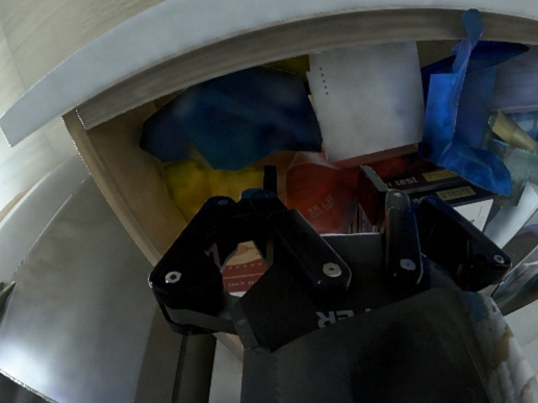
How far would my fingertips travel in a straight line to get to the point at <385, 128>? Approx. 5.8 centimeters
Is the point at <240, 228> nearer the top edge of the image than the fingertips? Nope
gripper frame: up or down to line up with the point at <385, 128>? Up
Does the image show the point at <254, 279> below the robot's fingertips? Yep
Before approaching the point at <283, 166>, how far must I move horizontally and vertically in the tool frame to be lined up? Left by 1.8 centimeters, then down by 1.8 centimeters
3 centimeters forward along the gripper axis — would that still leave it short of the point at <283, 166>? Yep
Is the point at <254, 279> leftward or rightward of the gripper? Left
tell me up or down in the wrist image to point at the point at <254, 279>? Down
